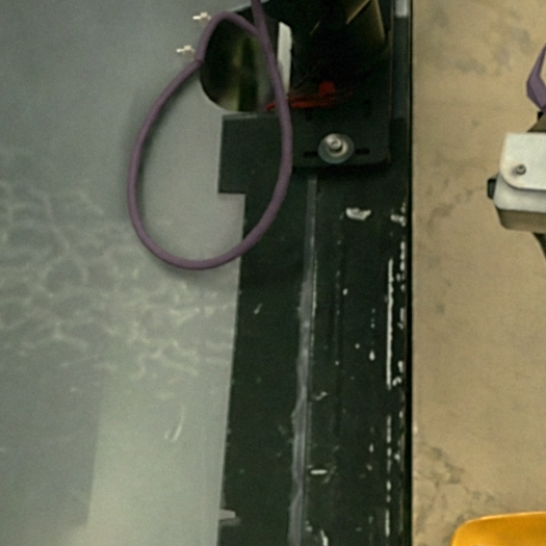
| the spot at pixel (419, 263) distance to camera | 1.19 m |
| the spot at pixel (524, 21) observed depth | 1.27 m |
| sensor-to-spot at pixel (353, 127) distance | 1.23 m |
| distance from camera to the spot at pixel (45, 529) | 1.13 m |
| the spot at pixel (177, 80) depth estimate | 1.27 m |
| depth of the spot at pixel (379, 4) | 1.28 m |
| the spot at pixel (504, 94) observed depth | 1.24 m |
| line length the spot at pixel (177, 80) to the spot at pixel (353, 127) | 0.13 m |
